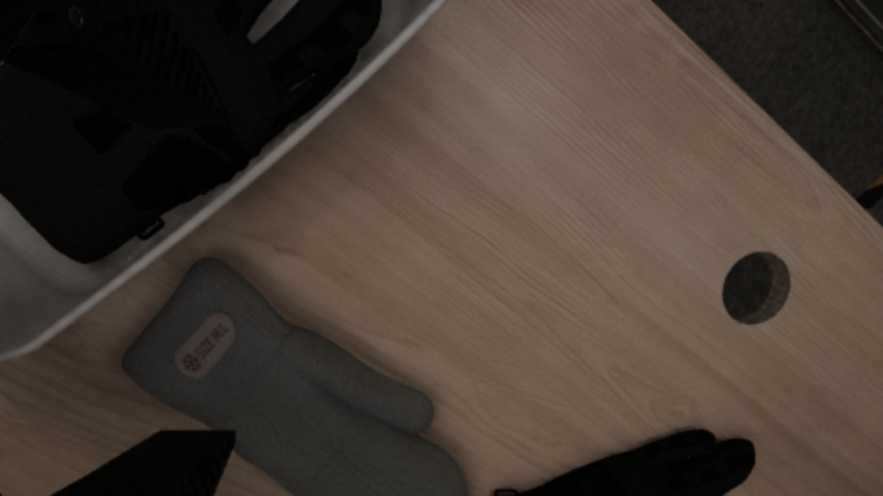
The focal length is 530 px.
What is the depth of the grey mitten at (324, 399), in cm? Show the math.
Actual size ≈ 8.8 cm
Opposite edges: (267, 481), (357, 353)
Size in the image = √((357 − 267)² + (481 − 353)²) = 156 px
Depth = focal length × actual size ÷ size in the image = 530 × 8.8 ÷ 156 = 29.9 cm
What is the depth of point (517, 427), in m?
0.349
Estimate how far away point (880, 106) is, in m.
1.027
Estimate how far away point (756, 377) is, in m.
0.366
